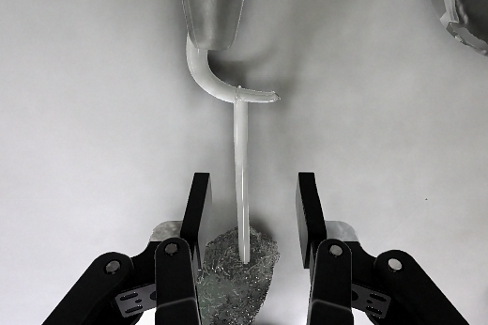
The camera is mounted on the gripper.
1. The point at [94, 10] or the point at [165, 73]: which one is nearer the fingertips? Return JSON.
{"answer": "point at [165, 73]"}
2. How close are the fingertips to the point at [343, 15], distance-wise (inches)? Return JSON.
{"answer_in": 4}
